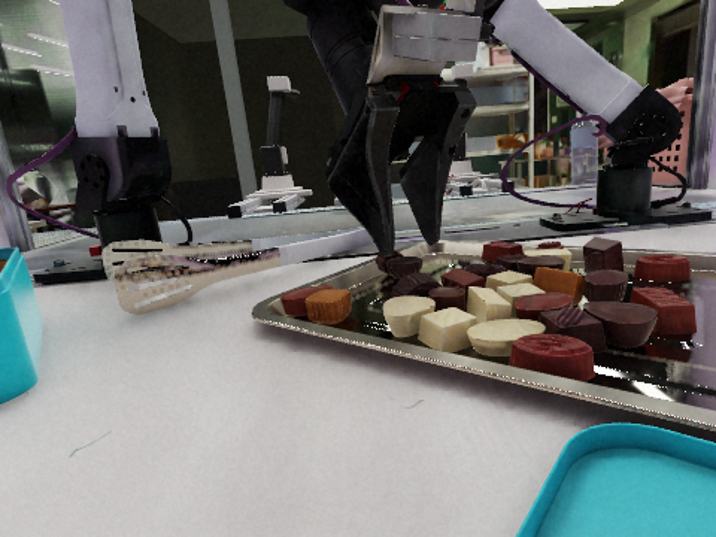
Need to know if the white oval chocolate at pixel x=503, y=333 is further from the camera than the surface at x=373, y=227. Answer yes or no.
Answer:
No.
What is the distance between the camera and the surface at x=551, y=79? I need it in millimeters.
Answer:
509 millimetres.
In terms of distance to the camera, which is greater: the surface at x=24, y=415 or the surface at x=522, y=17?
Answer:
The surface at x=522, y=17.
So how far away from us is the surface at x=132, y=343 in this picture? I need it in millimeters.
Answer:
296 millimetres.
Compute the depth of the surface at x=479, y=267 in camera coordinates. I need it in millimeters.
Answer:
316 millimetres.
